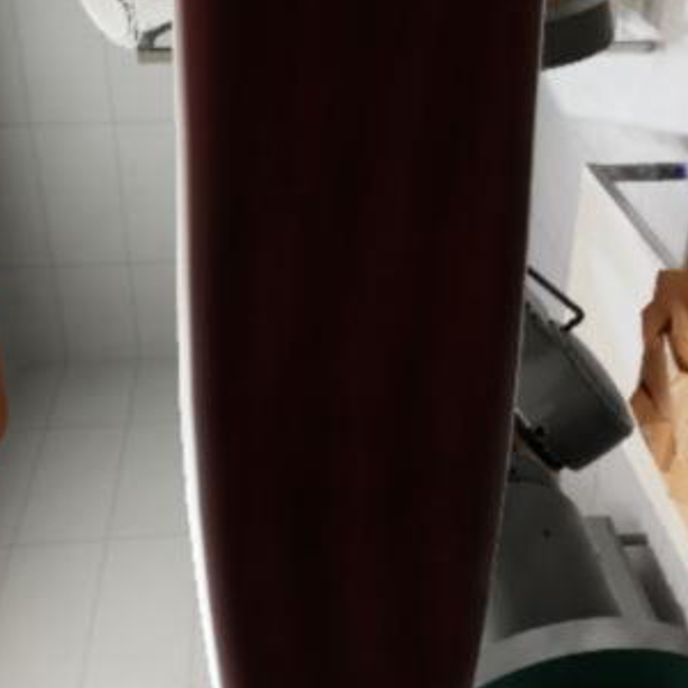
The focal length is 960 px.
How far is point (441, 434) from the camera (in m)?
0.073
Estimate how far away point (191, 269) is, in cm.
6.6
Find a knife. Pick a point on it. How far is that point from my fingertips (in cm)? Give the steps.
Where the fingertips would meet: pixel (318, 344), depth: about 6.5 cm
Knife: pixel (368, 397), depth: about 7.0 cm
Ahead = object depth - fingertip depth = 7.0 - 6.5 = 0.5 cm
Right of the fingertips: about 0.3 cm
Down from the fingertips: about 0.5 cm
Straight-line distance = sqrt(ahead^2 + right^2 + down^2) = sqrt(0.5^2 + 0.3^2 + 0.5^2) = 0.8 cm
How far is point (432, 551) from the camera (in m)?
0.078
